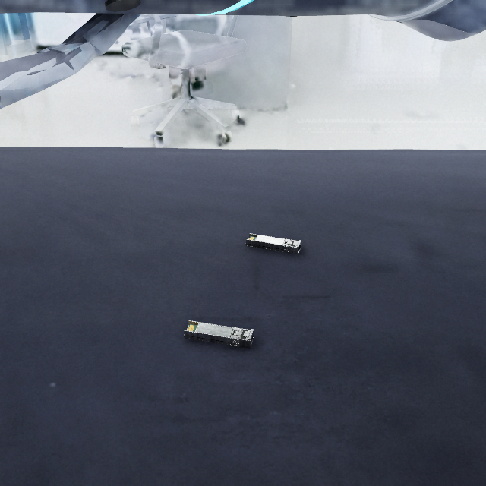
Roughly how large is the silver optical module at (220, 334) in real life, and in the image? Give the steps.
Actual span ≈ 5.7 cm
Edge pixels: (186, 330), (253, 339)
Span in the image = sqrt((253 - 186)^2 + (339 - 330)^2) = 68 px
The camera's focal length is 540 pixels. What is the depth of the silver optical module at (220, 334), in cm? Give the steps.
Depth = focal length * actual span / span in the image = 540 * 5.7 / 68 = 45.3 cm
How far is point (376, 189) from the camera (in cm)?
69.0
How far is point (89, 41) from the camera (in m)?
0.14
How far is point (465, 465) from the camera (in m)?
0.35
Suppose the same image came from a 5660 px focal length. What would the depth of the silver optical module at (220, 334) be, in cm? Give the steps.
Depth = focal length * actual span / span in the image = 5660 * 5.7 / 68 = 474.4 cm
